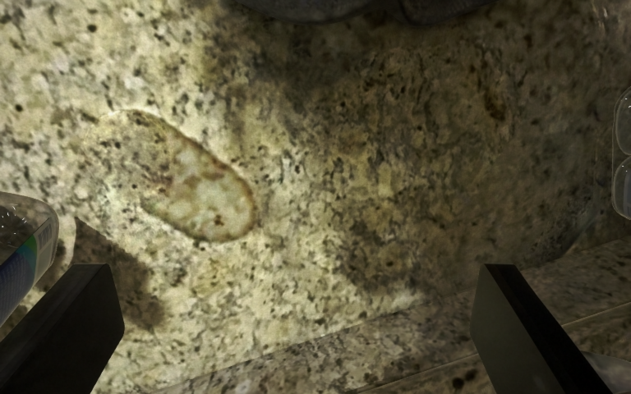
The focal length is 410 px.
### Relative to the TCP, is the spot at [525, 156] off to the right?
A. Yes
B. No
A.

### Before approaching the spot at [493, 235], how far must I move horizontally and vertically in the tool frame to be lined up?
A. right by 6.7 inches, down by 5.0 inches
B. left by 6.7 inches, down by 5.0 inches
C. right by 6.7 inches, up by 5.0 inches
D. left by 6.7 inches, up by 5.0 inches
A.

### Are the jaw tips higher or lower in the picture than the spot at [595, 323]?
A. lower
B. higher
B.

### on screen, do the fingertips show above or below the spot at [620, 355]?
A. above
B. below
A.

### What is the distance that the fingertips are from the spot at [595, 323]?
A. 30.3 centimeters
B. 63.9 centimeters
A.

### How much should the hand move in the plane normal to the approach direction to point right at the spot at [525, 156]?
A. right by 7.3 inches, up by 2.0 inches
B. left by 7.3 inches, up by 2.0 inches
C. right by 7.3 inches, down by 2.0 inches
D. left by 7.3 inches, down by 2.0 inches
C.

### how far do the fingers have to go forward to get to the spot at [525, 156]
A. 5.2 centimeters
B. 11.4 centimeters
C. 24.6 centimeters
C.

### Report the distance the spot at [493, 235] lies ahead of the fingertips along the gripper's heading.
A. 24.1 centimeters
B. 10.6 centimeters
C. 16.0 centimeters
A.

